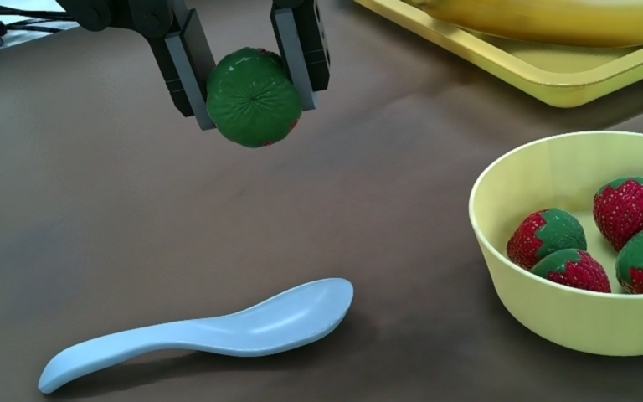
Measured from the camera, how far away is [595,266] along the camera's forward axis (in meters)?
0.310

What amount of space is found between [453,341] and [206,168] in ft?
0.717

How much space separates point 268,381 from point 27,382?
0.383ft

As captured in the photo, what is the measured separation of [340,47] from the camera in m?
0.610

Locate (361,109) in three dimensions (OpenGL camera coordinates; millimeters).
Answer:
(27, 63, -520)

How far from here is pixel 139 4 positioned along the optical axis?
236 mm

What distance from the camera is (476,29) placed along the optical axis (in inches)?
21.22

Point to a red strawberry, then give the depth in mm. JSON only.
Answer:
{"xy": [262, 105], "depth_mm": 248}

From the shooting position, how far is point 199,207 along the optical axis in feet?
1.483

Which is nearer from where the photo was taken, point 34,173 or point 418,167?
point 418,167

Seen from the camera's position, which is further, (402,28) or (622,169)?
(402,28)

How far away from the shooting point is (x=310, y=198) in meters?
0.442

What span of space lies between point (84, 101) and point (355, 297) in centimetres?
33.4

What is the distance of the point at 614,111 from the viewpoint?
1.538 feet

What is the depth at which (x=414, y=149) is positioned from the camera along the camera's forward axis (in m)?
0.468

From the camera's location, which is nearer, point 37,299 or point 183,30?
point 183,30

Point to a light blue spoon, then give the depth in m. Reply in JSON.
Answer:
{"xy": [274, 318], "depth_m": 0.354}

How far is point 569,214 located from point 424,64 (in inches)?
9.79

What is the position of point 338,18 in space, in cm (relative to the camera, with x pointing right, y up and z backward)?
(1.5, 16.0, -66.1)
